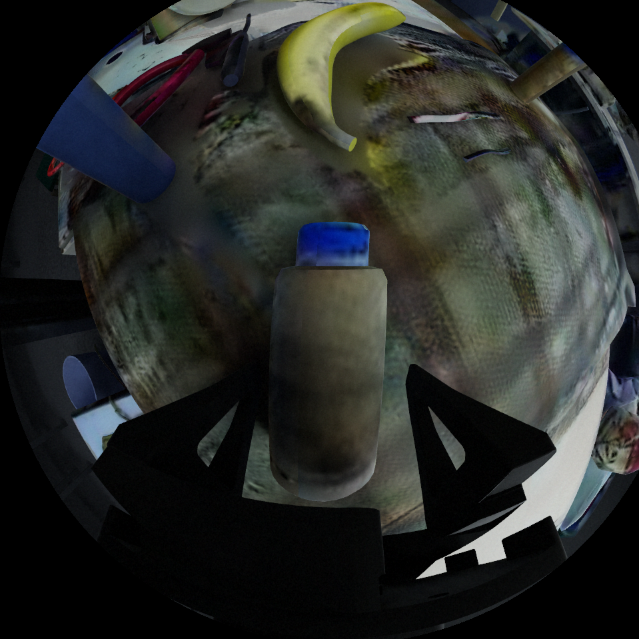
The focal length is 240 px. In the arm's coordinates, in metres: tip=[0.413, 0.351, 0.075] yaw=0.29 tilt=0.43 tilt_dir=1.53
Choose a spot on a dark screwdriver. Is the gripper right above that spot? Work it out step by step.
Dark screwdriver: pixel (230, 66)
Where the gripper would land: (329, 364)
Gap right in the image: about -0.075 m
Gap up in the image: about 0.198 m
Image right, in the arm's axes = (cos(yaw), sin(yaw)) = (cos(0.29), sin(0.29)) = (0.958, 0.286)
Image up, in the arm's axes = (-sin(yaw), cos(yaw)) = (-0.286, 0.958)
Move = gap right * image right + gap up * image up = -0.075 * (0.958, 0.286) + 0.198 * (-0.286, 0.958) = (-0.128, 0.168) m
New position = tip + move = (0.413, 0.351) + (-0.128, 0.168) = (0.285, 0.519) m
Distance to move = sqrt((-0.128)^2 + 0.168^2) = 0.211 m
Lined up (within 0.02 m)? 0.211 >= 0.02, so no
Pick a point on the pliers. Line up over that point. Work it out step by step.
Pliers: pixel (145, 120)
Where the gripper would land: (329, 364)
Gap right in the image: about -0.126 m
Gap up in the image: about 0.152 m
Image right, in the arm's axes = (cos(yaw), sin(yaw)) = (cos(0.29), sin(0.29)) = (0.958, 0.286)
Image up, in the arm's axes = (-sin(yaw), cos(yaw)) = (-0.286, 0.958)
Move = gap right * image right + gap up * image up = -0.126 * (0.958, 0.286) + 0.152 * (-0.286, 0.958) = (-0.164, 0.110) m
New position = tip + move = (0.413, 0.351) + (-0.164, 0.110) = (0.249, 0.461) m
Distance to move = sqrt((-0.164)^2 + 0.110^2) = 0.197 m
Already lined up (within 0.02 m)? 0.197 >= 0.02, so no
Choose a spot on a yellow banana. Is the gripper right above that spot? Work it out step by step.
Yellow banana: pixel (318, 38)
Where the gripper would land: (329, 364)
Gap right in the image: about -0.015 m
Gap up in the image: about 0.204 m
Image right, in the arm's axes = (cos(yaw), sin(yaw)) = (cos(0.29), sin(0.29)) = (0.958, 0.286)
Image up, in the arm's axes = (-sin(yaw), cos(yaw)) = (-0.286, 0.958)
Move = gap right * image right + gap up * image up = -0.015 * (0.958, 0.286) + 0.204 * (-0.286, 0.958) = (-0.073, 0.191) m
New position = tip + move = (0.413, 0.351) + (-0.073, 0.191) = (0.340, 0.542) m
Distance to move = sqrt((-0.073)^2 + 0.191^2) = 0.204 m
Lined up (within 0.02 m)? 0.204 >= 0.02, so no
